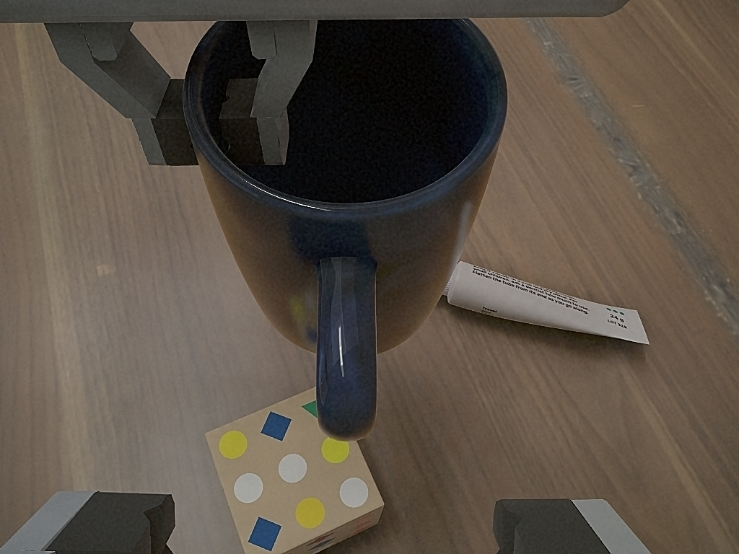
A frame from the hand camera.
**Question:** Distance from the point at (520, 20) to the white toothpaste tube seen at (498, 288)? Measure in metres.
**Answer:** 0.239 m

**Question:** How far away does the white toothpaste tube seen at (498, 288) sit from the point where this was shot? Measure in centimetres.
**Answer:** 33.6 cm

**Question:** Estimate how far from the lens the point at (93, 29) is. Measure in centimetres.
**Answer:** 14.1 cm

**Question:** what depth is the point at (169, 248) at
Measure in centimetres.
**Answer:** 36.8 cm

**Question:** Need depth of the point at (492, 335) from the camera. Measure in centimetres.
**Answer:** 35.0 cm

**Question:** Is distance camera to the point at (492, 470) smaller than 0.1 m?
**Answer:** No

